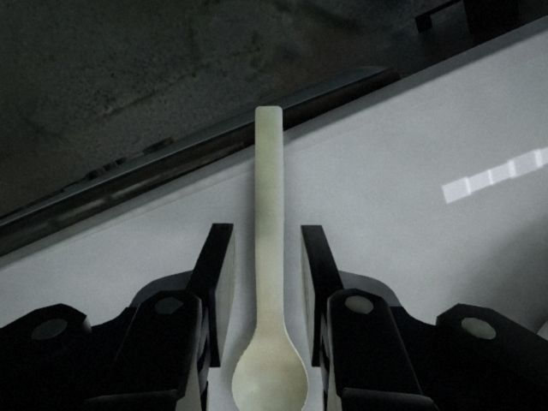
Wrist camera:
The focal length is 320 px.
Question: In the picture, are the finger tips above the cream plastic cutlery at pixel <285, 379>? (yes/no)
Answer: Yes.

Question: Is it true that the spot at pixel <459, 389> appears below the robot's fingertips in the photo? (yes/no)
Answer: Yes.

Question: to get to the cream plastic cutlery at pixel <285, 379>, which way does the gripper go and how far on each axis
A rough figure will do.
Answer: I'd say 1 cm to the right, 8 cm down and 2 cm forward.

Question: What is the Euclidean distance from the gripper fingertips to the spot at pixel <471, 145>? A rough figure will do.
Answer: I'd put it at 9 cm.

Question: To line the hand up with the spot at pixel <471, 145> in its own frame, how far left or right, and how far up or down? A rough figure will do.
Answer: The sideways and vertical offset from the gripper's axis to the spot at pixel <471, 145> is 8 cm to the right and 3 cm up.

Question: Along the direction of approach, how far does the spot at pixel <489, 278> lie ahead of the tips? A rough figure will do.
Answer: 3 cm ahead.

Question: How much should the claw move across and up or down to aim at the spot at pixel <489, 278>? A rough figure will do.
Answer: 10 cm to the right and 3 cm down.

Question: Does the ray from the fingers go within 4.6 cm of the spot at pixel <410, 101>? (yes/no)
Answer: No.

